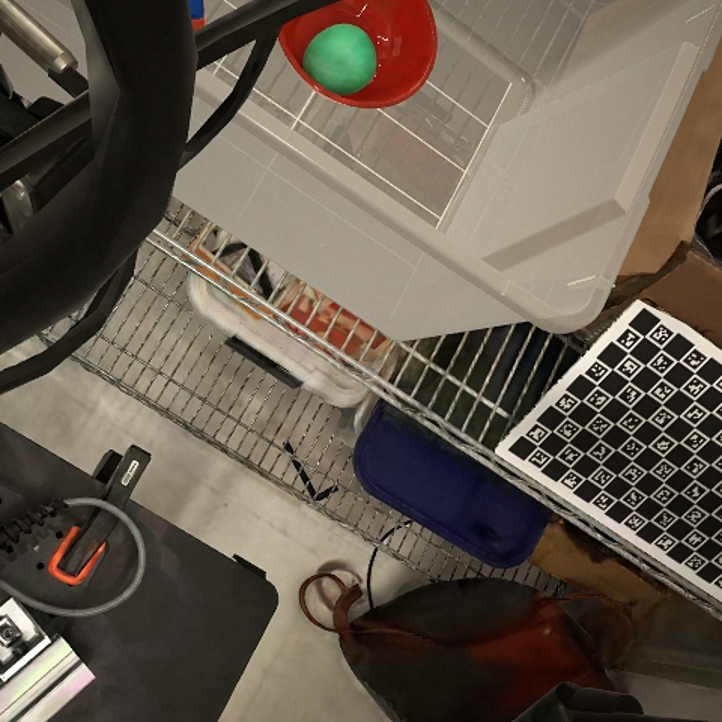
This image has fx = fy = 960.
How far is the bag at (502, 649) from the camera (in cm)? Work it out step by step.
Actual size ~ 44.3 cm
Edges: (339, 647), (627, 652)
Apparent size = sqrt((627 - 339)**2 + (652 - 647)**2) = 288 px
Depth = focal length * actual size / apparent size = 960 * 44.3 / 288 = 147.7 cm
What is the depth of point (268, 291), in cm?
124.2
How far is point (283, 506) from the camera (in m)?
1.569
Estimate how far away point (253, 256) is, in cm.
123.1
